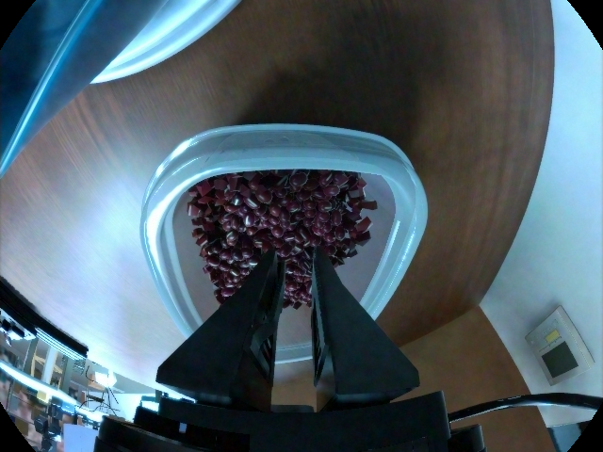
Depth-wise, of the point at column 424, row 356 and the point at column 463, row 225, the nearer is the point at column 463, row 225.
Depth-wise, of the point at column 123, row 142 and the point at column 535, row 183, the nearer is the point at column 123, row 142.
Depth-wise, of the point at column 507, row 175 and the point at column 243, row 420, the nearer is the point at column 243, row 420.
